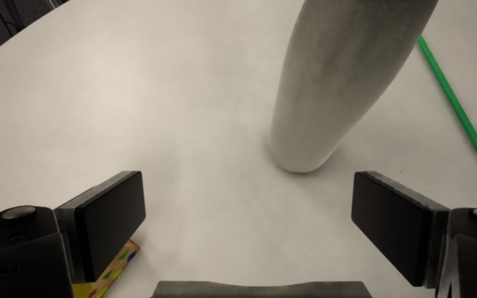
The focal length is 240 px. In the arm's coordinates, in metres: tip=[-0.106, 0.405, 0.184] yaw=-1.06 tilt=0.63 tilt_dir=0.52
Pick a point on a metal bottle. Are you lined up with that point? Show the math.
Metal bottle: at (344, 44)
Where the gripper would land if lowered straight down: (242, 226)
Error right in the picture ≈ 0.047 m
Error up in the picture ≈ 0.062 m
Picture right, in the arm's axes = (cos(yaw), sin(yaw)) = (cos(-1.06), sin(-1.06)) = (0.489, -0.872)
Picture up, in the arm's axes = (-sin(yaw), cos(yaw)) = (0.872, 0.489)
Move = error right × picture right + error up × picture up = 0.047 × (0.489, -0.872) + 0.062 × (0.872, 0.489) = (0.077, -0.011) m
Goal = tip + move = (-0.106, 0.405) + (0.077, -0.011) = (-0.029, 0.394) m
Length of the move = √(0.077² + (-0.011)²) = 0.078 m
Lined up (within 0.02 m)? 0.078 ≥ 0.02, so no
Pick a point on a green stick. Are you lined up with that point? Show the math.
Green stick: at (454, 99)
Where the gripper would land if lowered straight down: (242, 226)
Error right in the picture ≈ 0.264 m
Error up in the picture ≈ 0.149 m
Picture right, in the arm's axes = (cos(yaw), sin(yaw)) = (cos(-1.06), sin(-1.06)) = (0.489, -0.872)
Picture up, in the arm's axes = (-sin(yaw), cos(yaw)) = (0.872, 0.489)
Move = error right × picture right + error up × picture up = 0.264 × (0.489, -0.872) + 0.149 × (0.872, 0.489) = (0.259, -0.157) m
Goal = tip + move = (-0.106, 0.405) + (0.259, -0.157) = (0.153, 0.248) m
Length of the move = √(0.259² + (-0.157)²) = 0.303 m
Lined up (within 0.02 m)? 0.303 ≥ 0.02, so no
